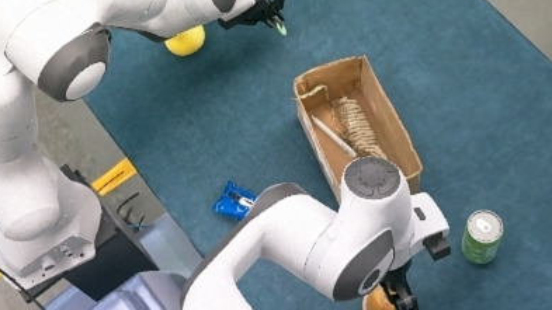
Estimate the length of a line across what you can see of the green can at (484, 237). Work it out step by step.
Actual span ≈ 5.5 cm
Edge pixels: (465, 231), (499, 242)
Span in pixels = √((499 − 465)² + (242 − 231)²) = 36 px
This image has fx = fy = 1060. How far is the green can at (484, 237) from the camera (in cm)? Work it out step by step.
Distance = focal length × actual span ÷ span in pixels = 1060 × 5.5 ÷ 36 = 161.9 cm
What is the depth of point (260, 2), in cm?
180.3
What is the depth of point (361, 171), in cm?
132.5
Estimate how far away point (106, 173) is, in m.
2.801
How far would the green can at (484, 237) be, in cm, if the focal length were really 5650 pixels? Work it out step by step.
Distance = focal length × actual span ÷ span in pixels = 5650 × 5.5 ÷ 36 = 863.2 cm
